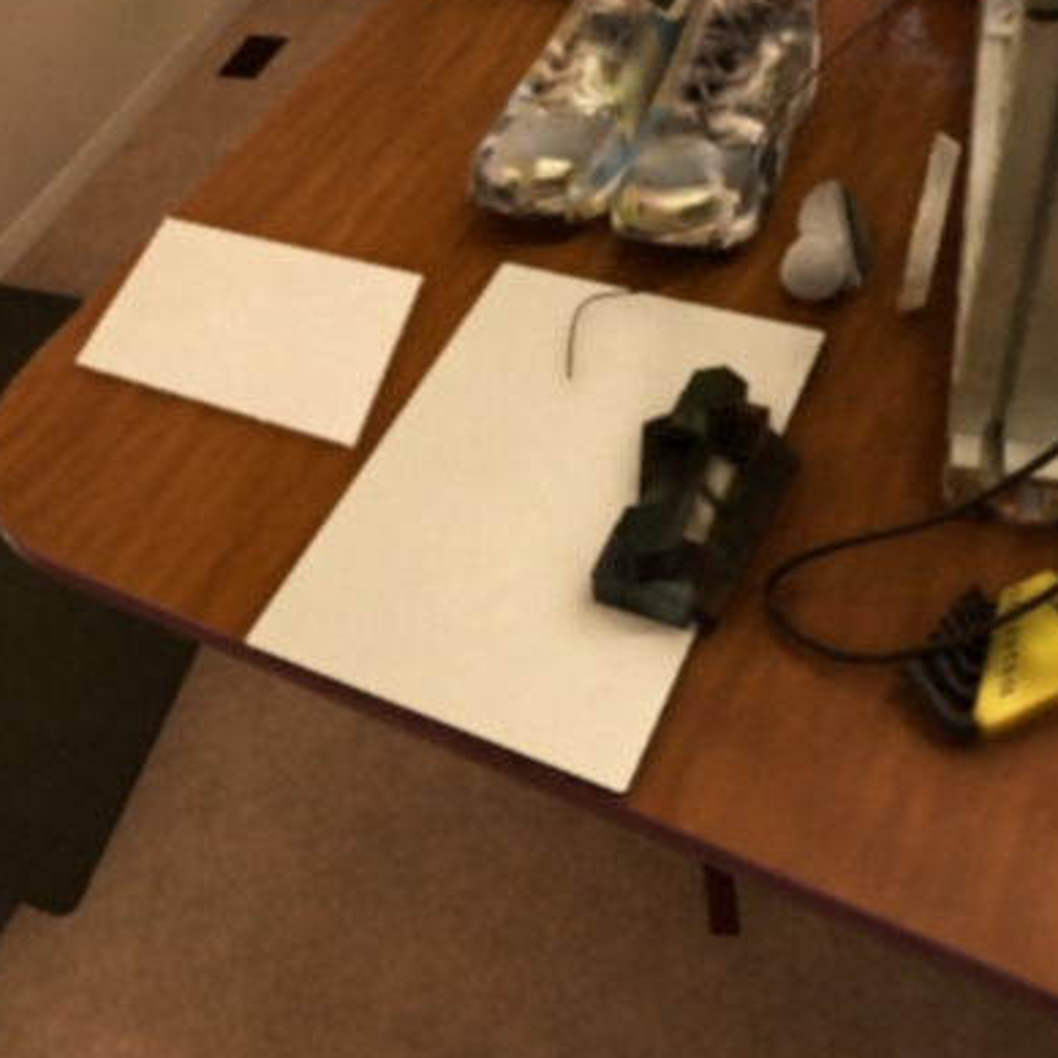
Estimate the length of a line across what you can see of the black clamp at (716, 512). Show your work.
Real size ~ 7.2 cm
Endpoints: (639, 472), (764, 538)
Size in pixels = sqrt((764 - 639)**2 + (538 - 472)**2) = 141 px
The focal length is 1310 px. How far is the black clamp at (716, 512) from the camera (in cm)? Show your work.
Depth = focal length * real size / size in pixels = 1310 * 7.2 / 141 = 66.9 cm
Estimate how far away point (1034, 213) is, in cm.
54.2
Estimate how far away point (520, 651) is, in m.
0.62
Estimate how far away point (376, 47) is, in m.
1.05
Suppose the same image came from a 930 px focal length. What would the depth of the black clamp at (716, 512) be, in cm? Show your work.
Depth = focal length * real size / size in pixels = 930 * 7.2 / 141 = 47.5 cm
